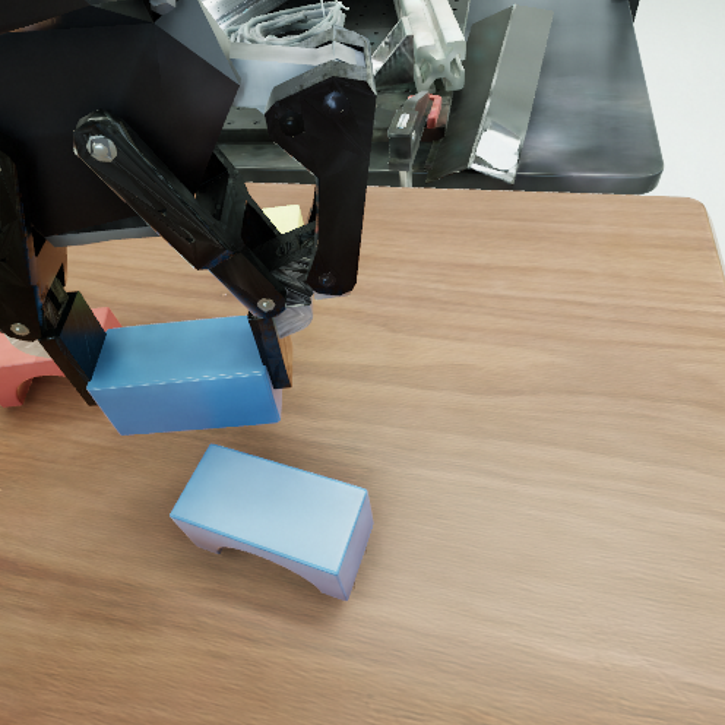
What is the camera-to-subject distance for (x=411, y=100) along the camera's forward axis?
1.301ft

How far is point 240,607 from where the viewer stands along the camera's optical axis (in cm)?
18.6

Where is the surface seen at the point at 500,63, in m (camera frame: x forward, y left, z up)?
(0.476, -0.121, 0.263)

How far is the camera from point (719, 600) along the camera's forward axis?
0.176 m

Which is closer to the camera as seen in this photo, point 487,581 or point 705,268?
point 487,581

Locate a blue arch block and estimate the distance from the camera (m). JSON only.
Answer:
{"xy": [225, 481], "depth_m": 0.182}

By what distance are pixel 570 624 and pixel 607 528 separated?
0.036m

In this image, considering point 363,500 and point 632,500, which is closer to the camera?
point 363,500

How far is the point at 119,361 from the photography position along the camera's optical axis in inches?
7.05

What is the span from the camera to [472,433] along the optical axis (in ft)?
0.722

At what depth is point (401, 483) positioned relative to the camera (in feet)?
0.687

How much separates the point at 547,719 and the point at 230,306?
215 mm

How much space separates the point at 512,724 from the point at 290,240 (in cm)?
15.3

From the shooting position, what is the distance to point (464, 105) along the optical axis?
456 millimetres

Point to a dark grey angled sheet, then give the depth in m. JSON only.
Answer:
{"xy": [507, 70], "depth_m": 0.470}

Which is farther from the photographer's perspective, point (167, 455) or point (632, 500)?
point (167, 455)

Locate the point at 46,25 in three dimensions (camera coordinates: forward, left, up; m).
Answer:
(0.092, 0.056, 0.060)

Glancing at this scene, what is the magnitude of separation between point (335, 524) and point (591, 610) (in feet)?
0.281

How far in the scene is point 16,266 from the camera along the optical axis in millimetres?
129
